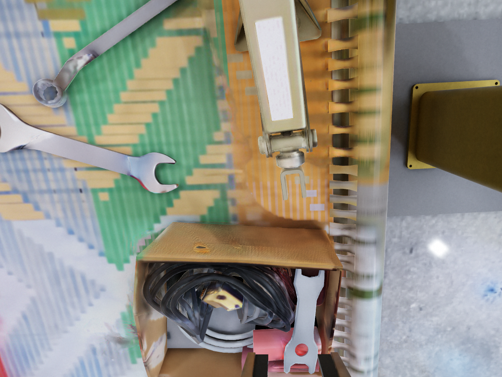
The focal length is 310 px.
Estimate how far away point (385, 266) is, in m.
0.871
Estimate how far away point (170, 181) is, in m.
0.344
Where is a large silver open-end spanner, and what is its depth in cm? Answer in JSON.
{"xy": [19, 138], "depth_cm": 32.1}
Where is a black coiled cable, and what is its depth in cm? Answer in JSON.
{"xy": [280, 311], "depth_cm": 29.2}
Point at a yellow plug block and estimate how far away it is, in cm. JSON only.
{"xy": [212, 293], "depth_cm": 28.4}
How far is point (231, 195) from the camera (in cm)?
35.1
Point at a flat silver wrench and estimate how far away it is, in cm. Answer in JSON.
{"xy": [312, 285], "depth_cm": 29.8}
